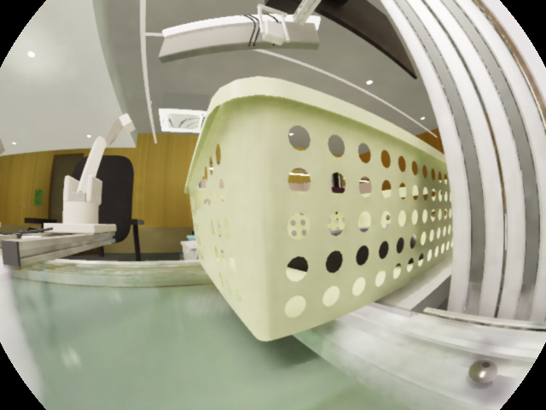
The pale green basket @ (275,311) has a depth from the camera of 2.5 inches.
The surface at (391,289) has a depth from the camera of 3.7 inches.
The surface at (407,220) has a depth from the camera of 3.9 inches.
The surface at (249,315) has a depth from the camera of 2.7 inches.
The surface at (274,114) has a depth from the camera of 2.4 inches.
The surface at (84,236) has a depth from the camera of 10.8 inches.
